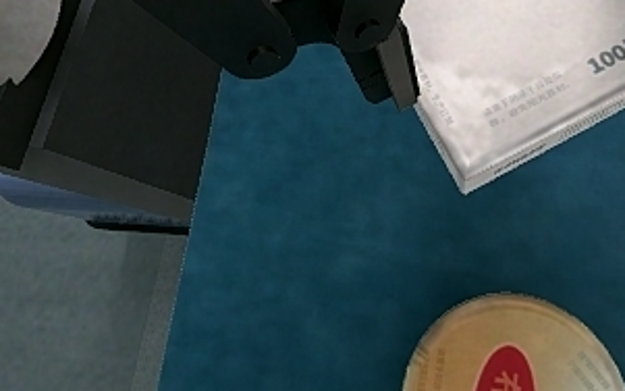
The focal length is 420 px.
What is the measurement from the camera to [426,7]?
110mm

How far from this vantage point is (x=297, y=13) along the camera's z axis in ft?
0.23

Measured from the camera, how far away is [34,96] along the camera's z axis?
29.6 cm

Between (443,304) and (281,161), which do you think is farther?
(281,161)

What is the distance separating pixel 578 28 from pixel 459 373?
0.388 feet

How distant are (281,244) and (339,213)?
1.34 inches

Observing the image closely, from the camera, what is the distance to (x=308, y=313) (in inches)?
8.55

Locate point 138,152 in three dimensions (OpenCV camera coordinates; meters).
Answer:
(-0.126, -0.036, 0.364)

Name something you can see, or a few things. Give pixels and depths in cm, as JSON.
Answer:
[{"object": "beige round lidded cup", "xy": [528, 375], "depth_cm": 13.6}]

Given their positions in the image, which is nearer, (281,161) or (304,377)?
(304,377)

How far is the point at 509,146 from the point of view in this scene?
0.10 m

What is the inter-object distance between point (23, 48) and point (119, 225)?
708mm

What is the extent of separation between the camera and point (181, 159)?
41.3 centimetres

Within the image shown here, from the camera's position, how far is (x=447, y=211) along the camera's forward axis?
0.20m

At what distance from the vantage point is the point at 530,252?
0.613 ft

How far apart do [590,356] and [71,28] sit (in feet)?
1.14

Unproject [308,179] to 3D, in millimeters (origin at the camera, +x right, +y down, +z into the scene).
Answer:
(2, -10, 233)
